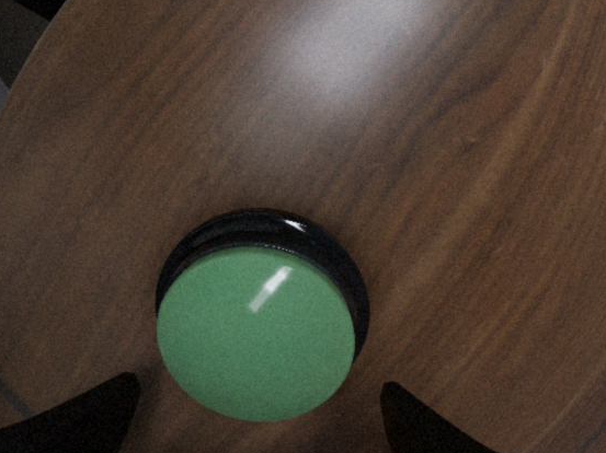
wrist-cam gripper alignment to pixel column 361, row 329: right 39 mm, up 4 mm
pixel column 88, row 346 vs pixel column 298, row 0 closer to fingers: pixel column 88, row 346
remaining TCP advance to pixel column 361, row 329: 28 mm
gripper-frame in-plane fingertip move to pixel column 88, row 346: left 94 mm, down 26 mm
